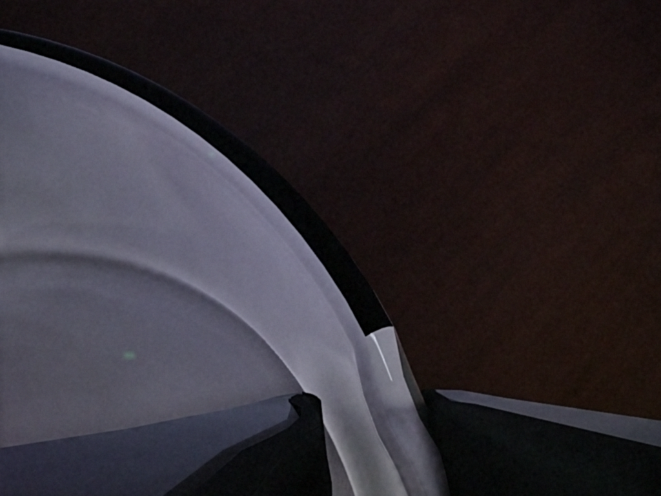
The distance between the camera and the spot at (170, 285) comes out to 10.5 centimeters.
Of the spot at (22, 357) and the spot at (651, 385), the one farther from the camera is the spot at (651, 385).
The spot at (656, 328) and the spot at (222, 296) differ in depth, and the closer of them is the spot at (222, 296).
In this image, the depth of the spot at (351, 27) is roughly 18.3 centimeters.
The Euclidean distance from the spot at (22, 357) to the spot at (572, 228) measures 10.7 centimeters.
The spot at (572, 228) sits 15.8 centimeters from the camera.
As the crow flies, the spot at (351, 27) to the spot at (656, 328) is 9.6 centimeters.
